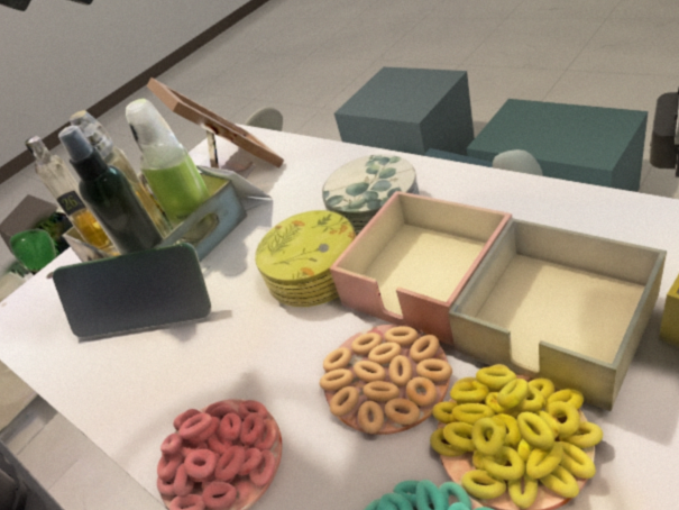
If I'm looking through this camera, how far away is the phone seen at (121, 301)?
56.2 cm

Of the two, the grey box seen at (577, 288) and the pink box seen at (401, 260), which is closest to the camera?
the grey box

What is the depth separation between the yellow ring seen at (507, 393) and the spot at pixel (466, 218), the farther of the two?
12.9 cm

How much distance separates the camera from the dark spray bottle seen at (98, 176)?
52.9 cm

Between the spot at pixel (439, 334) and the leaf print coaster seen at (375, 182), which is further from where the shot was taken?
the leaf print coaster seen at (375, 182)

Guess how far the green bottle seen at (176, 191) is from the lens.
60.6 cm

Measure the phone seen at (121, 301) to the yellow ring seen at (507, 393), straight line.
37.8 cm

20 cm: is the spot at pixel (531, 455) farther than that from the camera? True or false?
true

